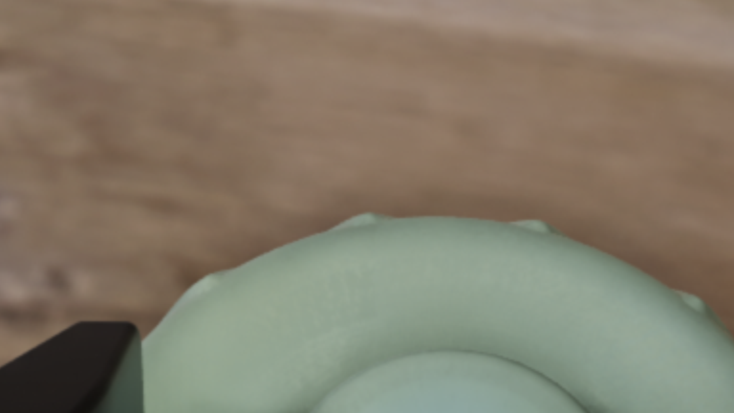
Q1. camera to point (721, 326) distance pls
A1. 14.0 cm

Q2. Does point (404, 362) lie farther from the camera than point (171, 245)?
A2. no

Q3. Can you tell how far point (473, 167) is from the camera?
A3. 16.3 cm

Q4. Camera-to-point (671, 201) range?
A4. 16.1 cm

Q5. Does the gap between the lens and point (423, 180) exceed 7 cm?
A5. yes

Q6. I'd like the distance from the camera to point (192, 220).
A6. 16.0 cm

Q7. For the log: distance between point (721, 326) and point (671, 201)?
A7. 2.4 cm

